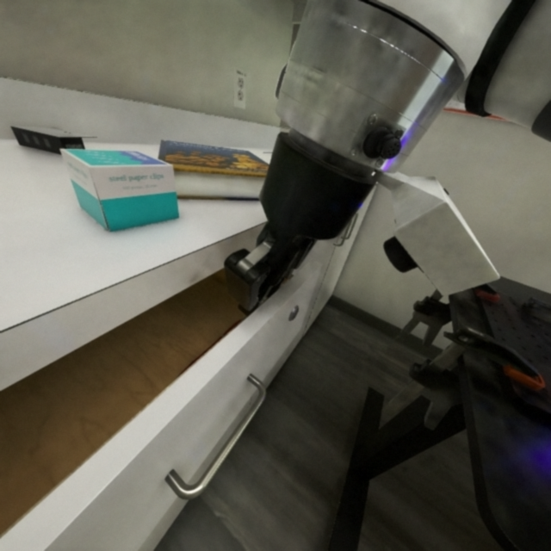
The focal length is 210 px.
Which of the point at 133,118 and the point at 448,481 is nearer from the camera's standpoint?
the point at 133,118

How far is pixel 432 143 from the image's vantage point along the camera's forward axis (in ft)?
2.762

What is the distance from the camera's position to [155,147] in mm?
606

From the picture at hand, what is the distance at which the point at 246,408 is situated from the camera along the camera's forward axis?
69.3 centimetres

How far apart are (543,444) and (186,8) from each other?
1143mm

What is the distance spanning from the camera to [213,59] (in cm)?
70.5

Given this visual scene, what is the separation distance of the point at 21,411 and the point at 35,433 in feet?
0.105

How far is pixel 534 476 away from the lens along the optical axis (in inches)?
7.63

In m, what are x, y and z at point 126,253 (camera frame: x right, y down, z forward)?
(-0.128, -0.019, 0.176)

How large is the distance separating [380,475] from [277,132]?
62.89 inches

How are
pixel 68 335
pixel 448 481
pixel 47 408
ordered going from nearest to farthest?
pixel 68 335 < pixel 47 408 < pixel 448 481

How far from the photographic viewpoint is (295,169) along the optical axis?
0.122 metres

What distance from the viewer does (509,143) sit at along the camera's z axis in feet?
2.418

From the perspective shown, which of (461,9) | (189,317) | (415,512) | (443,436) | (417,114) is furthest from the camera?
(415,512)

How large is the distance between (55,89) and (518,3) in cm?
73.8

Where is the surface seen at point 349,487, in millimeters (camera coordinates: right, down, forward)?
(242, 689, 669)

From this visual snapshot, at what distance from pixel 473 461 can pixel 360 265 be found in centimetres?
109.4

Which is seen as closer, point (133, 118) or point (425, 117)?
point (425, 117)

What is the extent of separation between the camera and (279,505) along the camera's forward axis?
664mm

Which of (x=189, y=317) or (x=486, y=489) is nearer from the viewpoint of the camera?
(x=486, y=489)

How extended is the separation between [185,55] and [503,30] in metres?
0.858

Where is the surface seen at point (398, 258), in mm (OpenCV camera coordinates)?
(65, -9, 109)

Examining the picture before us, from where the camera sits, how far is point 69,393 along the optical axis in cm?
22.3
